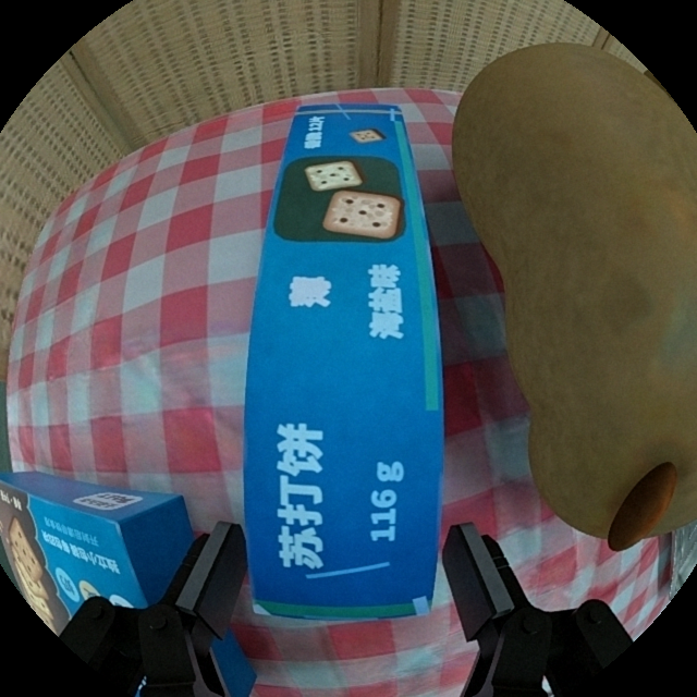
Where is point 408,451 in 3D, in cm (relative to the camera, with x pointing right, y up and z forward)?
(1.5, -2.6, 6.8)

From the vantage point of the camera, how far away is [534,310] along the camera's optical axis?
6.4cm

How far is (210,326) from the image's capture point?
12.7cm

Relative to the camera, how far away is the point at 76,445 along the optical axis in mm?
111

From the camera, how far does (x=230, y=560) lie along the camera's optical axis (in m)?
0.064

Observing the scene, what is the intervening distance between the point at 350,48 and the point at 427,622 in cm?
66.3

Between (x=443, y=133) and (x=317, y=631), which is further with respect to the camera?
(x=443, y=133)

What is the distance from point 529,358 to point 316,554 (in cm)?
7.9

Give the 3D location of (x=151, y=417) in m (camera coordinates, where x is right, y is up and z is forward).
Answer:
(-0.100, -0.035, 0.116)

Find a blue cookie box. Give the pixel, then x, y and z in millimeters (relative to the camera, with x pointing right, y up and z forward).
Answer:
(340,309), at (-2, 10, 76)

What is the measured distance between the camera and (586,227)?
0.149ft

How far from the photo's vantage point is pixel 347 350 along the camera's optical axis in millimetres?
73

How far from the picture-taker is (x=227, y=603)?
2.11 inches

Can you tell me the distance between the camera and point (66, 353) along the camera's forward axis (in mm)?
125

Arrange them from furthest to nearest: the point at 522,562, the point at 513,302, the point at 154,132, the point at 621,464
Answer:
the point at 154,132, the point at 522,562, the point at 513,302, the point at 621,464

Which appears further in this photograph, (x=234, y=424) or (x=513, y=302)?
(x=234, y=424)

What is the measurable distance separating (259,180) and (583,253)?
17.1 centimetres

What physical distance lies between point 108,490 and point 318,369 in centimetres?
13.8
